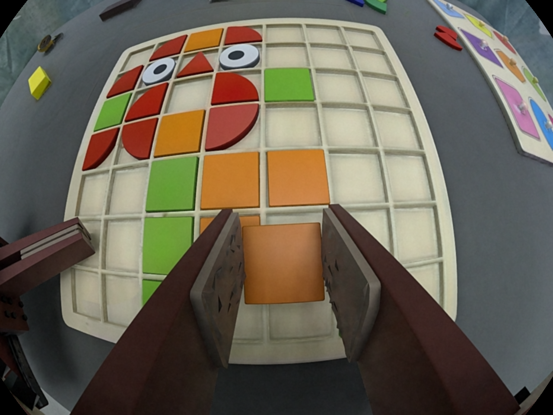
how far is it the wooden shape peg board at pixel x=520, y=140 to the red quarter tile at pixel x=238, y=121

0.233 meters

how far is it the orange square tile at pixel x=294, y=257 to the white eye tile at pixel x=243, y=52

0.126 meters

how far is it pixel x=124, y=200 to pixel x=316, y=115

0.111 meters

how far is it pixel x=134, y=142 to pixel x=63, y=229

0.060 meters

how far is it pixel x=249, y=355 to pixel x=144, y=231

0.072 meters

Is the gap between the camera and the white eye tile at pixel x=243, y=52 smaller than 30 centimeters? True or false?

True

